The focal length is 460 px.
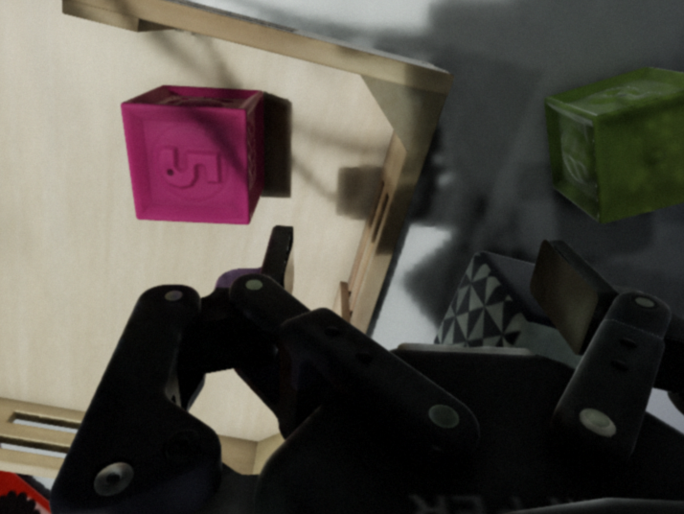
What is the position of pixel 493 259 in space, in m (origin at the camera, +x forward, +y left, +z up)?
(0.275, -0.090, -0.001)

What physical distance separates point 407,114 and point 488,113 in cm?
7.6

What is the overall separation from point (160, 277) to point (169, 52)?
13.5cm

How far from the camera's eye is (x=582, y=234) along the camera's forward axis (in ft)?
0.94

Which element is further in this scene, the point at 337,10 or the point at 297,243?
the point at 297,243

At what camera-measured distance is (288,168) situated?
0.26m

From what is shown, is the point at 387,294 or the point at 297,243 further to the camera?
the point at 387,294

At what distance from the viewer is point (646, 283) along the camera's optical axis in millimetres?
305

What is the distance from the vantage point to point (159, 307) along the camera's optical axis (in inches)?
4.06

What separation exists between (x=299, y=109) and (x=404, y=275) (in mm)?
124

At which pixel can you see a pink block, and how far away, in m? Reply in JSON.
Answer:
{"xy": [171, 127], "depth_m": 0.197}

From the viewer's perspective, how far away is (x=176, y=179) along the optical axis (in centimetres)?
20.6

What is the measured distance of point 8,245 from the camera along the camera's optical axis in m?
0.28

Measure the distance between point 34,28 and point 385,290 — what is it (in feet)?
0.79

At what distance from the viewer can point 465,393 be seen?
9.0 centimetres

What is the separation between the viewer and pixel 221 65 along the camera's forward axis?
23.1cm

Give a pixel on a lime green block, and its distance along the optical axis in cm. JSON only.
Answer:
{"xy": [600, 141], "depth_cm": 20.6}

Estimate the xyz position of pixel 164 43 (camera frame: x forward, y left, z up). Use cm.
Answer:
(22.5, 9.0, 10.8)
